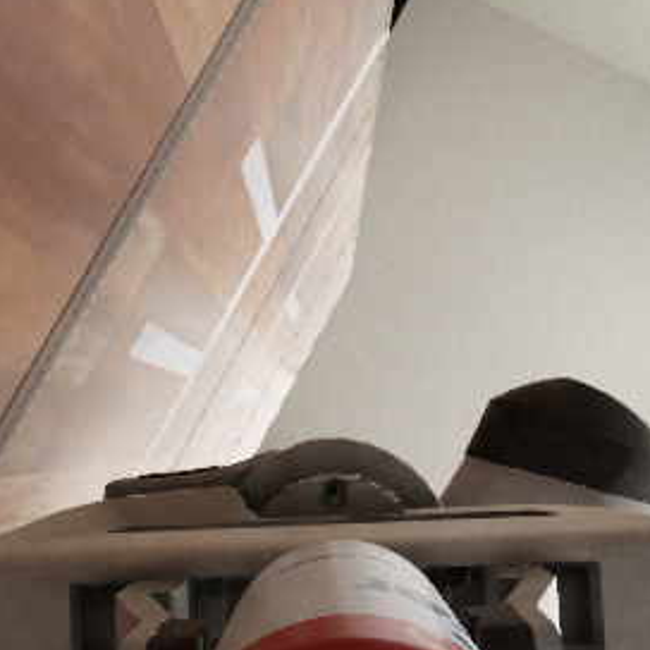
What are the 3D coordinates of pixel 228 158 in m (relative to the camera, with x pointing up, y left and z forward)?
(0.104, 0.062, 0.441)

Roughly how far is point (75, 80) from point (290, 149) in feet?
1.10

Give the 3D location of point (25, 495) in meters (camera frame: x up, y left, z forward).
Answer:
(-0.102, 0.175, 0.390)

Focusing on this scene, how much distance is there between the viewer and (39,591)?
16.4 centimetres

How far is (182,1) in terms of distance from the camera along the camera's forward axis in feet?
0.97

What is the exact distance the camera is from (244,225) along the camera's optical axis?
1.822ft

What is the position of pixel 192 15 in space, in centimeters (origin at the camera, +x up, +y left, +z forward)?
(13.5, 5.8, 30.8)

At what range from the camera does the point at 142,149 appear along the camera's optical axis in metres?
0.32

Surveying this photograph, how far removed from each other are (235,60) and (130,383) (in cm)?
22.6

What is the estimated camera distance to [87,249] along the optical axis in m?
0.32

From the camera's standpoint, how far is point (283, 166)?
578mm

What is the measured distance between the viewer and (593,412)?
302mm

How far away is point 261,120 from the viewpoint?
0.47 meters

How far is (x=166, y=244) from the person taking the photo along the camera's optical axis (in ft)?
1.35
